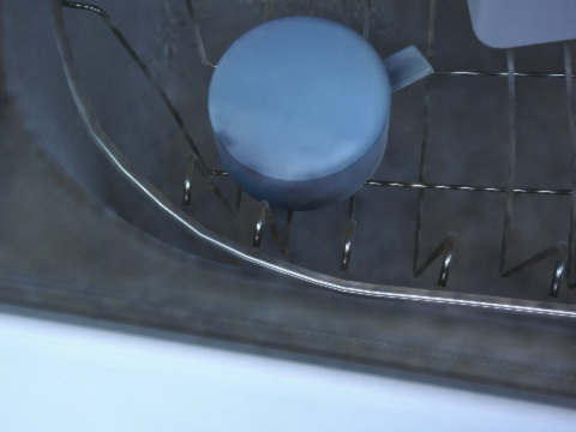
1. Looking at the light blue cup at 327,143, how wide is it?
0.077 meters
